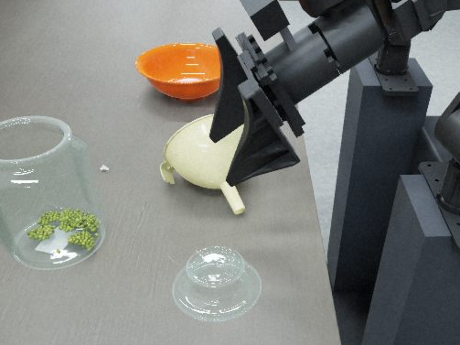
### What would you say the width of the glass jar lid is?
3.1 inches

### Which is further into the scene, the orange red bowl or the glass jar lid?
the orange red bowl

### distance from camera to the clear glass jar at column 39, row 168?
19.2 inches

### Tell me how far it is between the clear glass jar at column 39, row 168 and the glass jar lid at column 211, row 286.
8.1 inches

